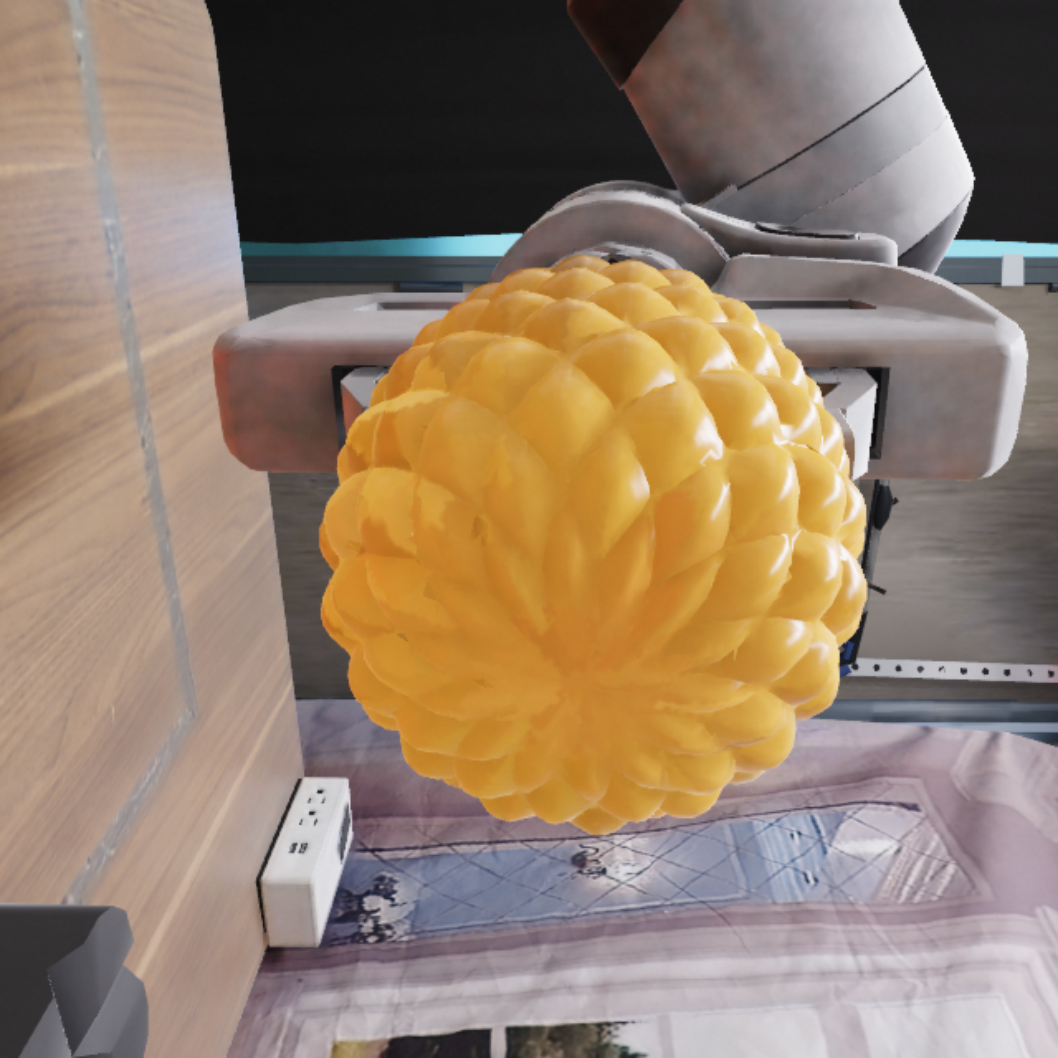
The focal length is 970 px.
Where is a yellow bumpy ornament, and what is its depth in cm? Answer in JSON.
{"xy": [552, 433], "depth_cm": 11.9}
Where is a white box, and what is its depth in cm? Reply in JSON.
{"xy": [305, 825], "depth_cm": 85.6}
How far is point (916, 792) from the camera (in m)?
0.951
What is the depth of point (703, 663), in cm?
12.3
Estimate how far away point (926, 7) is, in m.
1.688
